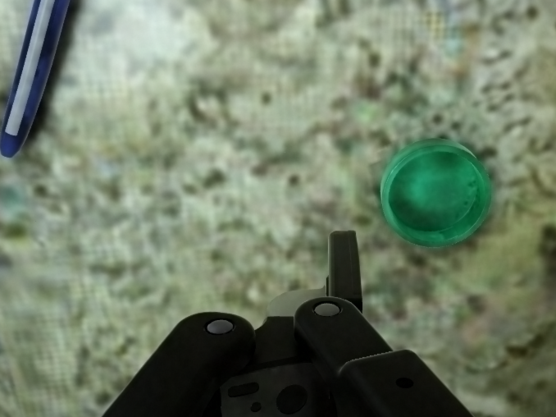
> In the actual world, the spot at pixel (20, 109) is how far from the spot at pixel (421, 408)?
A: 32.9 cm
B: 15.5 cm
B
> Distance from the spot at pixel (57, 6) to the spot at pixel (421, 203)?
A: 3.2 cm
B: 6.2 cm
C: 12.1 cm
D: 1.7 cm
C
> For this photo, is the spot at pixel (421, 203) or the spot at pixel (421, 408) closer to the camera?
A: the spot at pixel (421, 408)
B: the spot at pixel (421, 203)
A
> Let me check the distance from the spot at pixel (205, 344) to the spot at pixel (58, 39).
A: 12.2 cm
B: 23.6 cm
A
